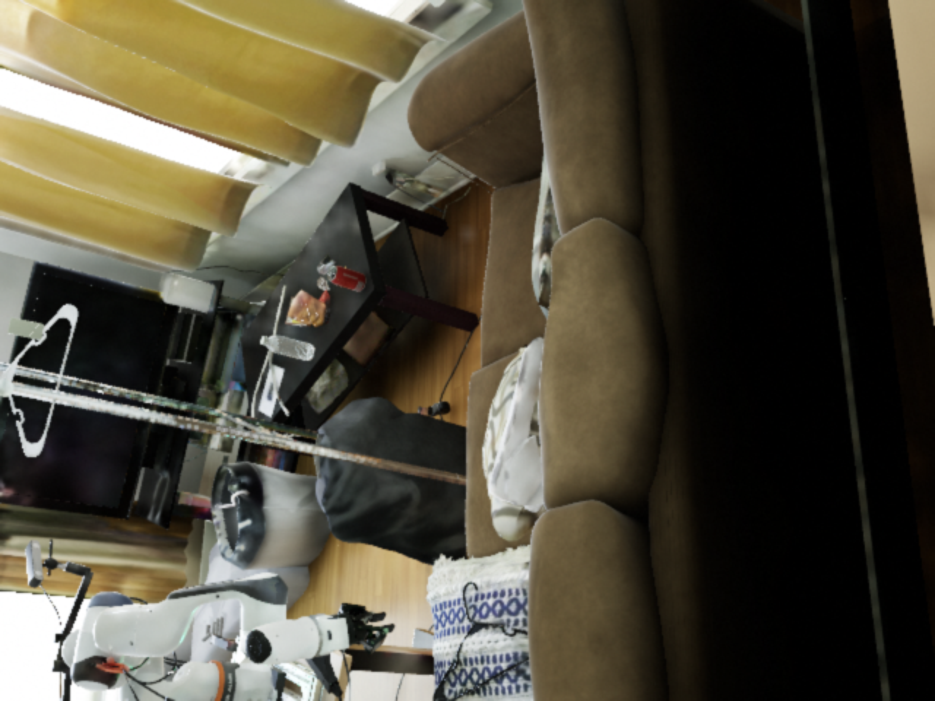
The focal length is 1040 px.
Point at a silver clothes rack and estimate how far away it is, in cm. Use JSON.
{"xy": [25, 390], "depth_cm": 229.3}
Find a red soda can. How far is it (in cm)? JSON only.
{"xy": [342, 275], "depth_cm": 350.5}
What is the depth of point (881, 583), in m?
2.106
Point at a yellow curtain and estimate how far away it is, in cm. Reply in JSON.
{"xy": [183, 219], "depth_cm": 380.6}
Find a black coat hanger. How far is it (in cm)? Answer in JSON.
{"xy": [440, 688], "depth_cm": 244.2}
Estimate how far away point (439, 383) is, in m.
3.874
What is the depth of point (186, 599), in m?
2.225
